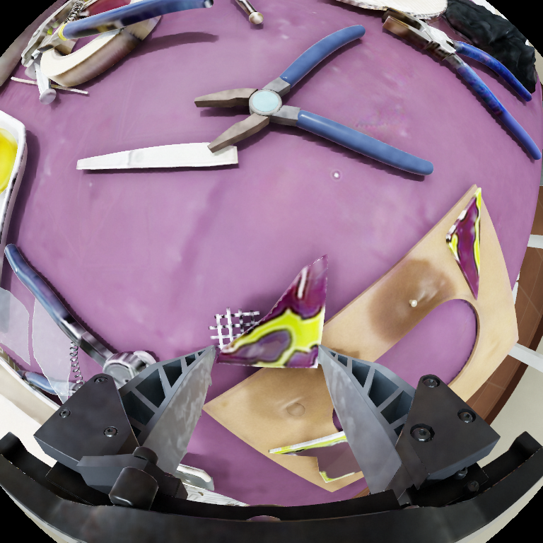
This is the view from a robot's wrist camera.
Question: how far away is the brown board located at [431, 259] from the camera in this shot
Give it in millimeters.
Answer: 121mm

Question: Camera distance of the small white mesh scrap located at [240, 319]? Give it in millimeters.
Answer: 125mm

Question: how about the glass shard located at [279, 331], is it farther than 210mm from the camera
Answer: No

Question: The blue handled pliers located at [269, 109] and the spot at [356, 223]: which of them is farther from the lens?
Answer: The spot at [356, 223]

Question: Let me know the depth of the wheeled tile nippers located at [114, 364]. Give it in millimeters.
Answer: 113mm

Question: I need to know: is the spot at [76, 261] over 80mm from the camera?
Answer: Yes

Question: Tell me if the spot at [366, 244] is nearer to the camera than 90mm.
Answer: No

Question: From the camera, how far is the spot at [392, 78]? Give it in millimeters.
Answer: 106mm

